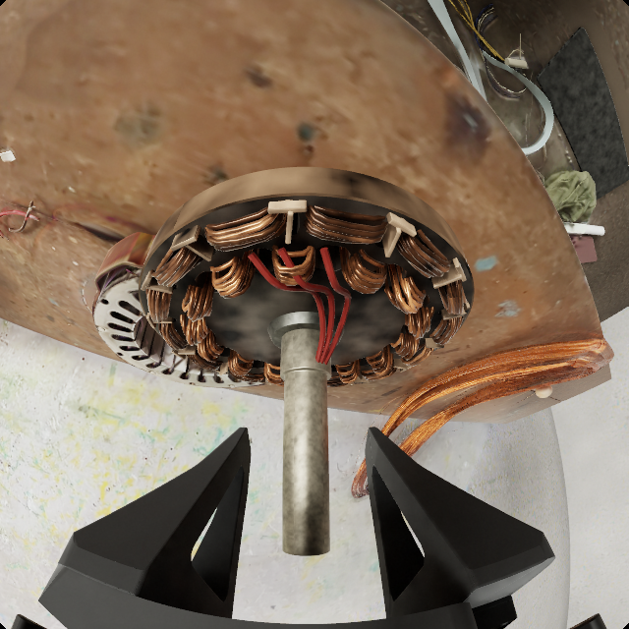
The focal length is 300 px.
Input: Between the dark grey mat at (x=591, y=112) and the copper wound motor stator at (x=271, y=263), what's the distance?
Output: Taking depth into account, the dark grey mat at (x=591, y=112) and the copper wound motor stator at (x=271, y=263) are 0.874 m apart.
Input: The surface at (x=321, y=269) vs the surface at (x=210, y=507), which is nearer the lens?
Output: Looking at the surface at (x=321, y=269) and the surface at (x=210, y=507), what sits nearer the lens is the surface at (x=210, y=507).
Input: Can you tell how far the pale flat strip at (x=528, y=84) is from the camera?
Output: The range from the camera to the pale flat strip at (x=528, y=84) is 0.379 m.
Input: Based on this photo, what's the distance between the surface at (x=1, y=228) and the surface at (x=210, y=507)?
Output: Straight-line distance, the surface at (x=1, y=228) to the surface at (x=210, y=507): 0.215 m.
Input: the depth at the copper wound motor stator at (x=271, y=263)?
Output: From where the picture was taken, the copper wound motor stator at (x=271, y=263) is about 0.094 m away.
